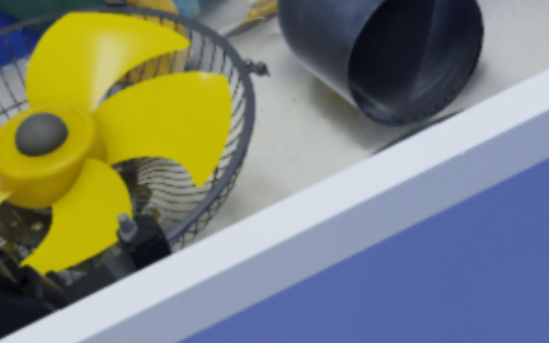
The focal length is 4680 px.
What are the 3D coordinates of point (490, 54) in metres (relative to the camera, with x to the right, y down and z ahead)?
(0.152, -0.082, 3.302)

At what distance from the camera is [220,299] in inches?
96.51

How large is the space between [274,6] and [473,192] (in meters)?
0.922

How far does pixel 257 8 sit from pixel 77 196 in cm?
32.5

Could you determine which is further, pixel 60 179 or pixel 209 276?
pixel 60 179

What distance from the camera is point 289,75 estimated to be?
131.65 inches

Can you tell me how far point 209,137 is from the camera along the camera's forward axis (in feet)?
10.229

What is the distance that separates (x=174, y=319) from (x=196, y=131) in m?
0.689

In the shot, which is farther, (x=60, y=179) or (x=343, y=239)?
(x=60, y=179)

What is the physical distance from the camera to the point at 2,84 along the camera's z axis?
342.3cm

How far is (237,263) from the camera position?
244.3 cm

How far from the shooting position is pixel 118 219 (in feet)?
9.620

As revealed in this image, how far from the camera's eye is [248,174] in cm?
327.4

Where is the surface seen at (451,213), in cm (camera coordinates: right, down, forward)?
(9.4, 2.2, 248.5)

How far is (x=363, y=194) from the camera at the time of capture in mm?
2457

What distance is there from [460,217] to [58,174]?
68.0 centimetres
